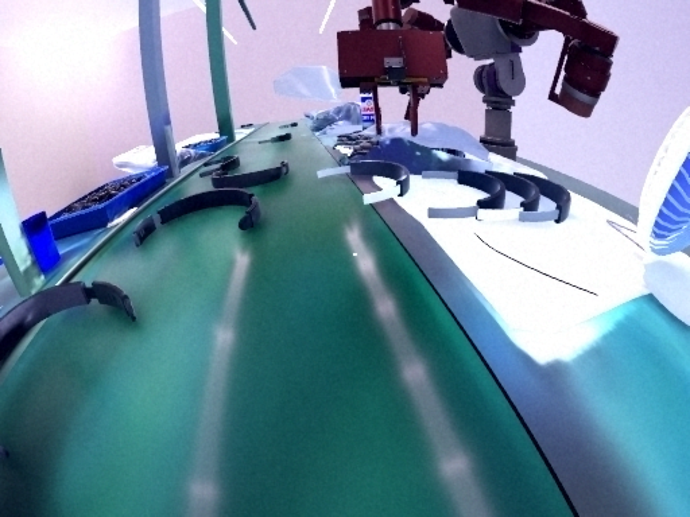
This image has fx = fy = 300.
| 3D dist point (543,486) to point (283,392) | 14.2 centimetres. |
| 3D dist the black headphone headband at (73,292) to point (229,257) | 17.4 centimetres. |
| 3D dist point (410,381) to point (299,384) | 6.1 centimetres. |
